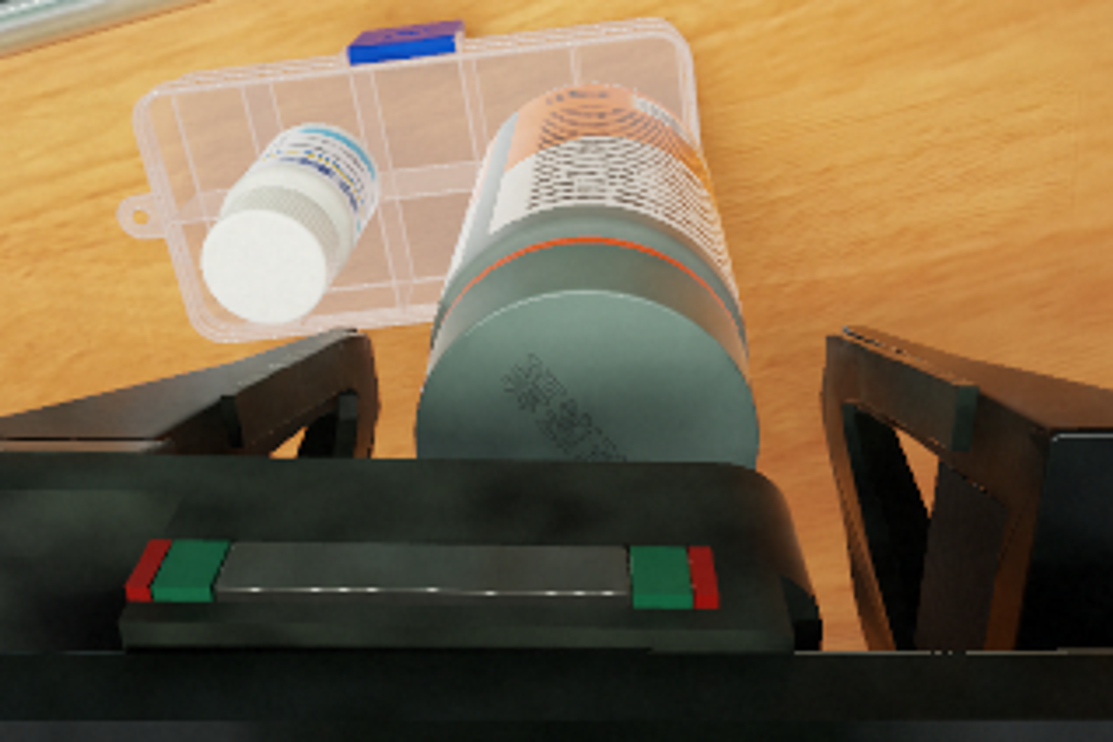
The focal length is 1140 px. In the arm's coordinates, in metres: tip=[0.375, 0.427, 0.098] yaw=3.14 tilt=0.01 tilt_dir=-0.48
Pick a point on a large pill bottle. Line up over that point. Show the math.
Large pill bottle: at (645, 194)
Going straight down, the gripper lands at: (601, 173)
Gap right in the image ≈ 0.008 m
Gap up in the image ≈ 0.019 m
Image right, in the arm's axes = (cos(yaw), sin(yaw)) = (cos(3.14), sin(3.14)) = (-1.000, 0.002)
Image up, in the arm's axes = (-sin(yaw), cos(yaw)) = (-0.002, -1.000)
Move = gap right × image right + gap up × image up = 0.008 × (-1.000, 0.002) + 0.019 × (-0.002, -1.000) = (-0.008, -0.019) m
New position = tip + move = (0.375, 0.427) + (-0.008, -0.019) = (0.367, 0.408) m
Length of the move = √((-0.008)² + (-0.019)²) = 0.021 m
Lined up to begin with (within 0.02 m)? 0.021 ≥ 0.02, so no
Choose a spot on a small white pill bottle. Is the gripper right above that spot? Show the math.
Small white pill bottle: at (302, 169)
Going straight down, the gripper lands at: (601, 173)
Gap right in the image ≈ -0.060 m
Gap up in the image ≈ 0.011 m
Image right, in the arm's axes = (cos(yaw), sin(yaw)) = (cos(3.14), sin(3.14)) = (-1.000, 0.002)
Image up, in the arm's axes = (-sin(yaw), cos(yaw)) = (-0.002, -1.000)
Move = gap right × image right + gap up × image up = -0.060 × (-1.000, 0.002) + 0.011 × (-0.002, -1.000) = (0.060, -0.011) m
New position = tip + move = (0.375, 0.427) + (0.060, -0.011) = (0.435, 0.416) m
Length of the move = √(0.060² + (-0.011)²) = 0.061 m
Lined up (within 0.02 m)? 0.061 ≥ 0.02, so no
